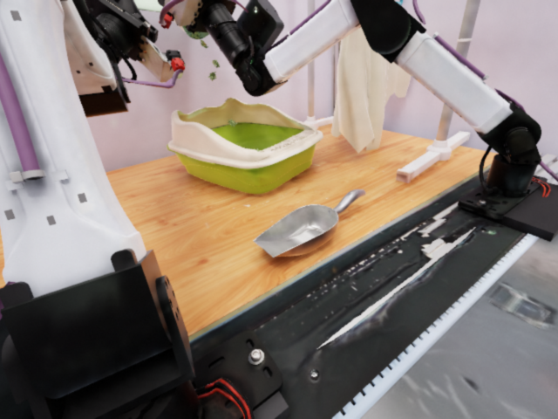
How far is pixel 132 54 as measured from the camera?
49.4cm

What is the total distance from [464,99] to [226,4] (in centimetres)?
48.1

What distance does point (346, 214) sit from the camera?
1.616 ft

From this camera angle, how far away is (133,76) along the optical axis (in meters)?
0.426

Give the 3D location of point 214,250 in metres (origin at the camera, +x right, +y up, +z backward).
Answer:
(-0.103, -0.067, -0.443)

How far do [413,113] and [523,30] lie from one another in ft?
1.081

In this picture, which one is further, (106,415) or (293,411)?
(293,411)

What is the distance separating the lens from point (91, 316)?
6.09 inches

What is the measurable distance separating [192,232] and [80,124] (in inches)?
13.18

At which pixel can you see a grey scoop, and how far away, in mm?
(303, 234), 450 mm

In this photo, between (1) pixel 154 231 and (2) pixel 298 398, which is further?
(1) pixel 154 231

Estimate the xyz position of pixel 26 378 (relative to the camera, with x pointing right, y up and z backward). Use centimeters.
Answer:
(-14.0, -9.4, -15.6)

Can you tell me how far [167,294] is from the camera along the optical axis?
0.598ft

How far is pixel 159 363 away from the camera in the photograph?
0.617 feet

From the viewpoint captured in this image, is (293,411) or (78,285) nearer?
(78,285)

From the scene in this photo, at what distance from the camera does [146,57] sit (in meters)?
0.491

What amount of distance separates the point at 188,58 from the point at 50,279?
0.844 meters

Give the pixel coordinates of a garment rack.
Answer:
[433, 154]

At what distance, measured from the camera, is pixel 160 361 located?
189mm
